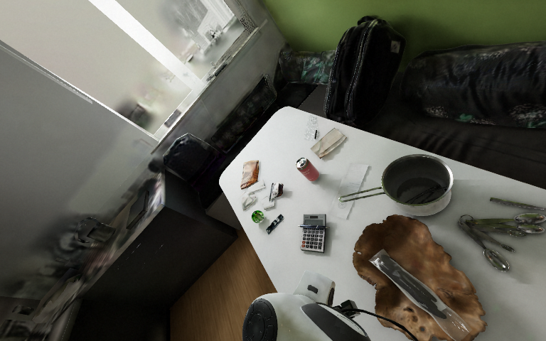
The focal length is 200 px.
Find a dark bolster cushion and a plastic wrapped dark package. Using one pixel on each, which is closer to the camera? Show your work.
Dark bolster cushion: pixel (495, 100), depth: about 78.0 cm
Plastic wrapped dark package: pixel (424, 295), depth: about 47.7 cm
Depths: 47.7 < 78.0
Closer: plastic wrapped dark package
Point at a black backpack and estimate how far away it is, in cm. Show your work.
Location: (355, 72)
Edge pixels: (333, 61), (392, 81)
Size in the image = sqrt((392 - 333)^2 + (81 - 61)^2) = 62 px
Actual size: about 34.1 cm
Distance from the camera = focal length * actual size / size in the image = 200 * 34.1 / 62 = 110.0 cm
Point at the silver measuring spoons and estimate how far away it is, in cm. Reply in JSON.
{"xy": [470, 230], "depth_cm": 52.6}
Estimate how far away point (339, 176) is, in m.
0.882
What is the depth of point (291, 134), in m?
1.271
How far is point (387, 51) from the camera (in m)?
1.002
